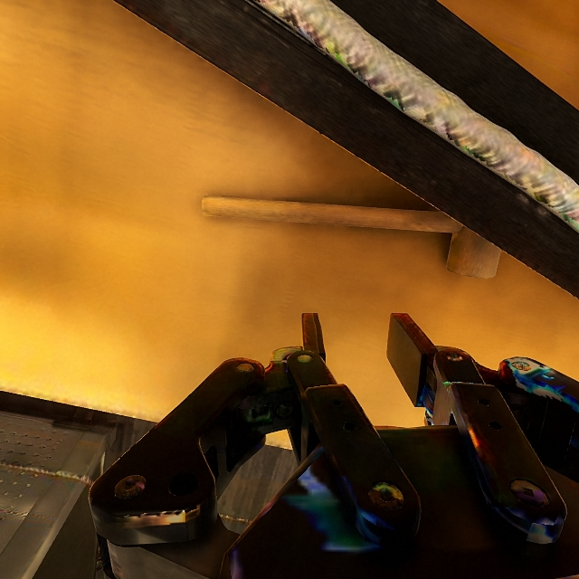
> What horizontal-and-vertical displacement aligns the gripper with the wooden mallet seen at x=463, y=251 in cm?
7.5 right; 2.0 up
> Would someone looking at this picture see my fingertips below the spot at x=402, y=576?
no
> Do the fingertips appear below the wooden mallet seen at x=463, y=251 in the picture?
yes
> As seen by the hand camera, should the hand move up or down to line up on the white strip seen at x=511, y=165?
up
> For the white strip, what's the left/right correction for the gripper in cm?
7.0 right
